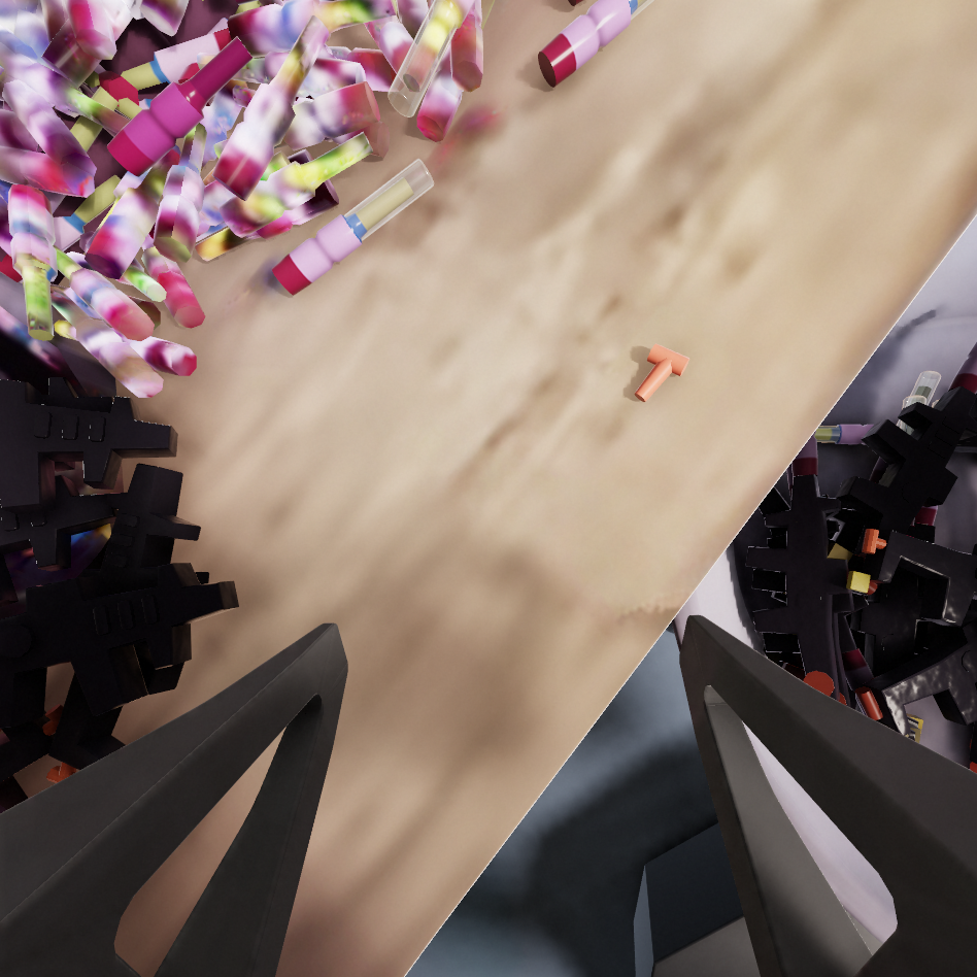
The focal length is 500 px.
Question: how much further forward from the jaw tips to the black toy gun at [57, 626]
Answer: 1.3 inches more.

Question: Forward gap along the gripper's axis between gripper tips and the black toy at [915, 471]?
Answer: 4.8 inches ahead.

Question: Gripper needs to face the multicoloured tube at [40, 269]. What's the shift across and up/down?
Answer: Slide 6.2 inches left and 2.6 inches up.

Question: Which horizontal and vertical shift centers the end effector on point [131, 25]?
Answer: Go 5.2 inches left and 5.4 inches up.

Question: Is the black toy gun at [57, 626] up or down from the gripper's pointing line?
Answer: Move down.

